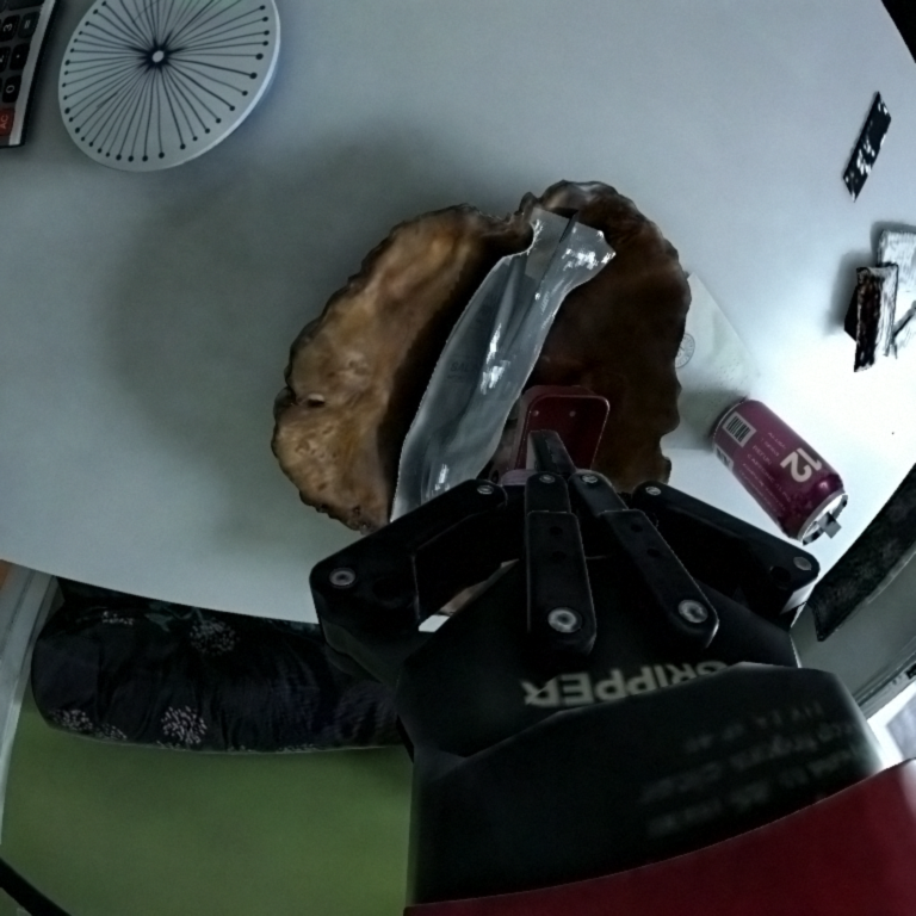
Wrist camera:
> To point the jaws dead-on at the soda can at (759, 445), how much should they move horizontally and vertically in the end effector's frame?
20.2 cm right, then 4.9 cm down.
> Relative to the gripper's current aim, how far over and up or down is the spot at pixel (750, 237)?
17.0 cm right, then 10.4 cm up.
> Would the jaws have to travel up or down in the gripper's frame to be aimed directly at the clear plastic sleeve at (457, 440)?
Down.
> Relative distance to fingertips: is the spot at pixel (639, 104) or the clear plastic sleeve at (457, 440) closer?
The clear plastic sleeve at (457, 440).
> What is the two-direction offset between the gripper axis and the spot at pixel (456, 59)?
3.3 cm left, then 17.5 cm up.
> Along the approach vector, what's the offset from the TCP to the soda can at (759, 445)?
11.8 cm.
